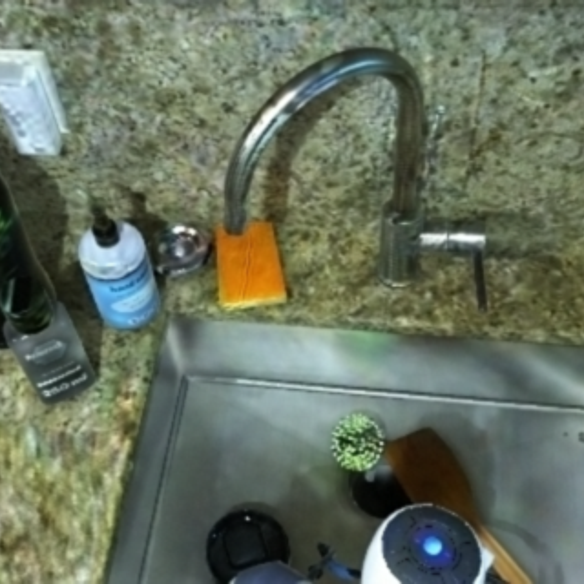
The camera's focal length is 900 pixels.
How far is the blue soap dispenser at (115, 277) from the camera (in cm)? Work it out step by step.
True size ≈ 6.7 cm
Endpoints: (89, 286), (151, 267)
Size in pixels = sqrt((151 - 89)^2 + (286 - 267)^2) = 65 px
Depth = focal length * true size / size in pixels = 900 * 6.7 / 65 = 92.8 cm
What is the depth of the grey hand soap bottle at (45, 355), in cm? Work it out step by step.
True size ≈ 6.2 cm
Endpoints: (22, 366), (80, 341)
Size in pixels = sqrt((80 - 22)^2 + (366 - 341)^2) = 63 px
Depth = focal length * true size / size in pixels = 900 * 6.2 / 63 = 88.6 cm
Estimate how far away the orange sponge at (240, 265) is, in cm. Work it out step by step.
True size ≈ 7.3 cm
Endpoints: (217, 267), (280, 264)
Size in pixels = sqrt((280 - 217)^2 + (267 - 264)^2) = 63 px
Depth = focal length * true size / size in pixels = 900 * 7.3 / 63 = 104.3 cm
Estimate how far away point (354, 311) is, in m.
1.003
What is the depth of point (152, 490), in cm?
103.8
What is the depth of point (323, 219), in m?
1.058
